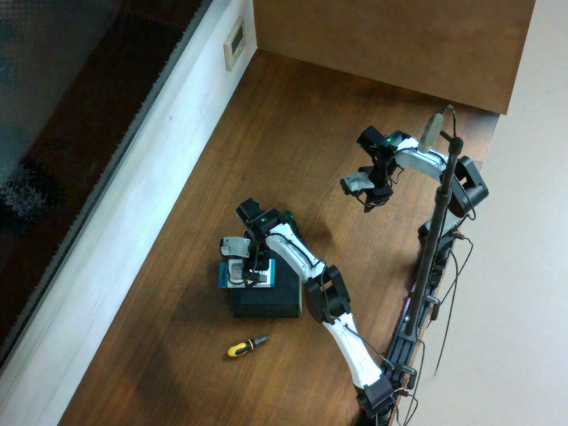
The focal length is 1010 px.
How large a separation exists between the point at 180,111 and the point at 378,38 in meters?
0.66

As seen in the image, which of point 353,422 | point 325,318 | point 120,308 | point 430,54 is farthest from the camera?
point 430,54

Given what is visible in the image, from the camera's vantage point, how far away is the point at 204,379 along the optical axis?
2.69 metres

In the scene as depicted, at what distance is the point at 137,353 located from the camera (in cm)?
273.9

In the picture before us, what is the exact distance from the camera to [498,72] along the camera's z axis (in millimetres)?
2971

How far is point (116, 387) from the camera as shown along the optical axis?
2.69 metres

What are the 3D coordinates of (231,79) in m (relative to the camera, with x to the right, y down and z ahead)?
(-0.164, -0.413, 3.141)

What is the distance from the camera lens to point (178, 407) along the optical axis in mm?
2654

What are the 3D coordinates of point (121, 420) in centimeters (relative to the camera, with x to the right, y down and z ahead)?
(-42.2, 54.0, 263.9)

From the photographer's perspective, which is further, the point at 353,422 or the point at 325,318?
the point at 353,422

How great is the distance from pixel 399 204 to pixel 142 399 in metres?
0.93

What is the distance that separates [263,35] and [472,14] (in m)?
0.72

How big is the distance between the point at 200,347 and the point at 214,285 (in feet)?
0.64

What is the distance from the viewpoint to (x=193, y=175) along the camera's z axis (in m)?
3.04

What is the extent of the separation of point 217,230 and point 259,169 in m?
0.24

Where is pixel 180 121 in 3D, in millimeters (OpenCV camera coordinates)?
(-287, -254, 2826)

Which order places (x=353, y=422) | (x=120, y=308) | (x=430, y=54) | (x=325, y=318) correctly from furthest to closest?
(x=430, y=54) > (x=120, y=308) > (x=353, y=422) > (x=325, y=318)

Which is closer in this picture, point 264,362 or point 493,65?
point 264,362

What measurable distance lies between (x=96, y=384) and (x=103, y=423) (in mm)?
113

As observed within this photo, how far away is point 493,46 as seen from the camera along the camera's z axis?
113.71 inches

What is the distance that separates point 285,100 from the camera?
3181 mm

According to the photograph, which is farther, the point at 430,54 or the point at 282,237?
the point at 430,54

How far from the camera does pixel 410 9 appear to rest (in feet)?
9.46
